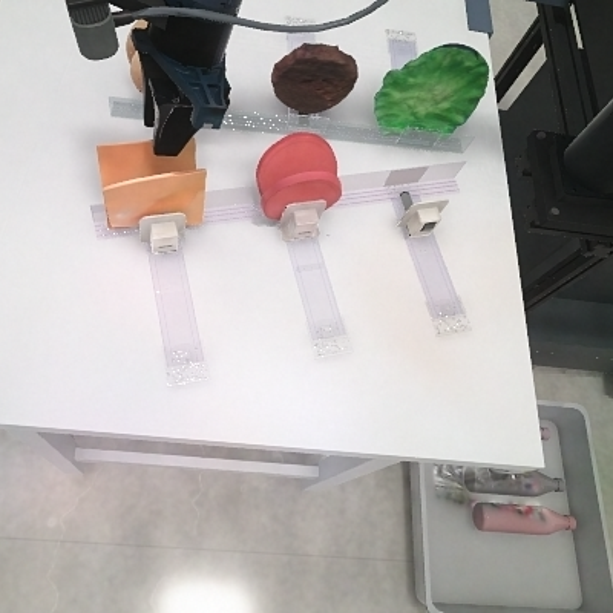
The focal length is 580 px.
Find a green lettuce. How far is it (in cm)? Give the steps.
Position in the image: (434, 94)
Opposite edges: (383, 81), (485, 91)
Span in pixels = √((485 - 383)² + (91 - 81)²) = 102 px
Real span ≈ 11.3 cm
Depth = focal length · real span / span in pixels = 580 · 11.3 / 102 = 64.3 cm
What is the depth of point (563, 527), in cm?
123.9
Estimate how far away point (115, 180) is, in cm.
52.3
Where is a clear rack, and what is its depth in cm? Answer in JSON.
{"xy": [232, 203], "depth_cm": 59.2}
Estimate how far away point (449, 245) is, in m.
0.618
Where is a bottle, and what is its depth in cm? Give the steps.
Position in the image: (552, 523)
Opposite edges: (472, 516), (576, 523)
Span in pixels = √((576 - 472)² + (523 - 516)²) = 104 px
Real span ≈ 22.2 cm
Depth = focal length · real span / span in pixels = 580 · 22.2 / 104 = 123.8 cm
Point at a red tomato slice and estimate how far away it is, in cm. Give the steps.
Position in the image: (272, 206)
Opposite edges: (260, 202), (341, 185)
Span in pixels = √((341 - 260)² + (202 - 185)²) = 83 px
Real span ≈ 7.6 cm
Depth = focal length · real span / span in pixels = 580 · 7.6 / 83 = 53.1 cm
